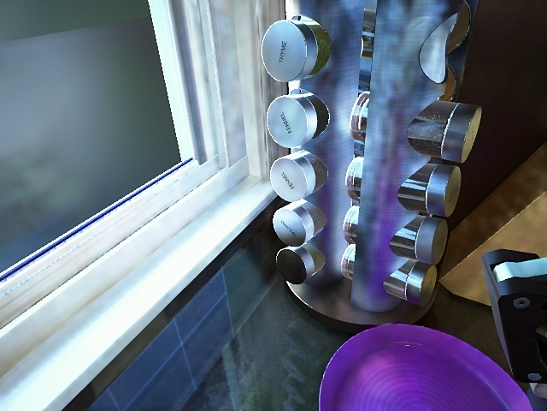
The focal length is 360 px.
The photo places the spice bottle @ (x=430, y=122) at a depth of 27 centimeters.
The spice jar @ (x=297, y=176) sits 33 centimeters from the camera.
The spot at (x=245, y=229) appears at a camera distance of 54 centimeters.
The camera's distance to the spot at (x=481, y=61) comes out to 40 centimeters.
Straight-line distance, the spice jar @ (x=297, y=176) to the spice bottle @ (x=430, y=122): 12 centimeters.
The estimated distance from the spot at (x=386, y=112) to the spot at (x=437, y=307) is 27 centimeters.
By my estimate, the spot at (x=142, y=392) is 36 centimeters from the camera.
